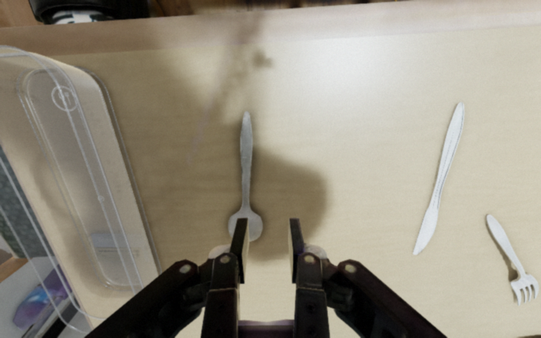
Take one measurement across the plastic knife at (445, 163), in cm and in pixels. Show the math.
Real size: about 15.8 cm
Endpoints: (421, 252), (462, 102)
Size in the image = sqrt((462 - 421)^2 + (252 - 102)^2) = 156 px
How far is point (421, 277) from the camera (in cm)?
26.6
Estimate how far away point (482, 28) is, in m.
0.178
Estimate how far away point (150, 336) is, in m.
0.092
